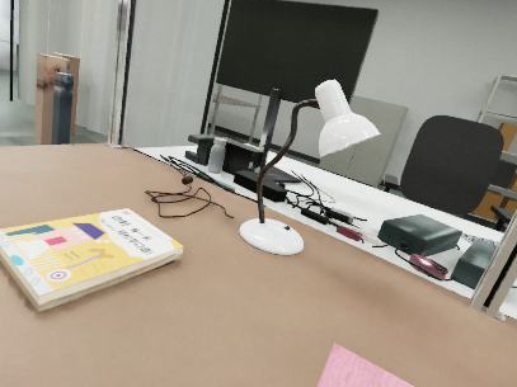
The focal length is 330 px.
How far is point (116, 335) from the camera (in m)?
0.386
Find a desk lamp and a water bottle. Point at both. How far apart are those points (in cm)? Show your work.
Desk lamp: pixel (335, 132), depth ≈ 55.6 cm
Water bottle: pixel (216, 166), depth ≈ 110.1 cm
Offset across the image ≈ 25.2 cm
Depth offset = 110.1 − 55.6 = 54.5 cm
Total distance = √(offset across the image² + depth offset²) = √(25.2² + 54.5²) = 60.0 cm
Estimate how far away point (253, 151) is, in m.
1.083
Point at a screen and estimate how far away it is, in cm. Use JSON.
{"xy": [267, 39], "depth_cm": 112.2}
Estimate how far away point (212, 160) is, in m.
1.096
